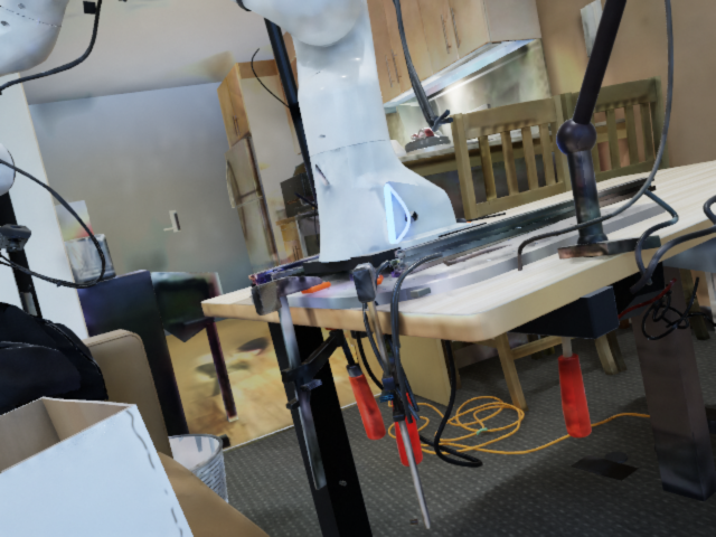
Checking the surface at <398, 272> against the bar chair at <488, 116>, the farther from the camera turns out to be the bar chair at <488, 116>.
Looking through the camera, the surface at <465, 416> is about 7.6 ft away.
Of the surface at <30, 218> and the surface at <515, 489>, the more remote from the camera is the surface at <30, 218>.
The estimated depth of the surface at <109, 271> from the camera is 8.3 ft.
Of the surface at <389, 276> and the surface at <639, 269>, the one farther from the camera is the surface at <389, 276>.
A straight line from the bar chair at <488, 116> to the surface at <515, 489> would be 4.0 ft long.
